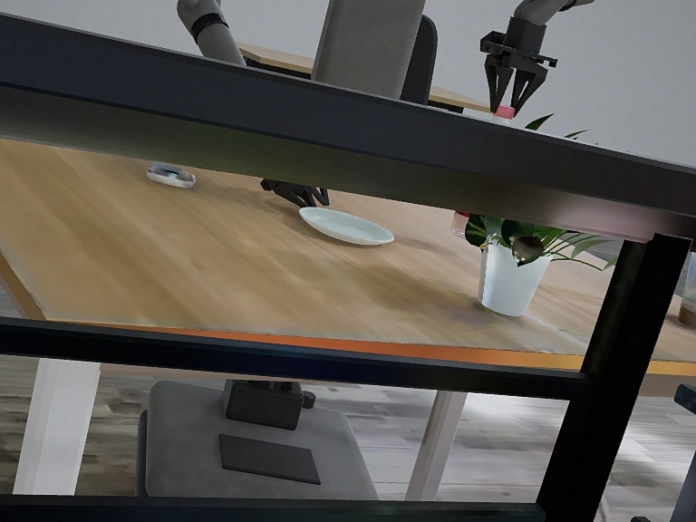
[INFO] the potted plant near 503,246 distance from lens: 4.6 ft
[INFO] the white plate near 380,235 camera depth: 5.5 ft
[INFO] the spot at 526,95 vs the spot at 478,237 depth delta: 0.9 ft
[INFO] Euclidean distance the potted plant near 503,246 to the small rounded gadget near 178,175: 1.8 ft
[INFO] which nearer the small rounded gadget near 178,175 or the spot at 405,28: the small rounded gadget near 178,175
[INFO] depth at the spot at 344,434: 7.9 ft
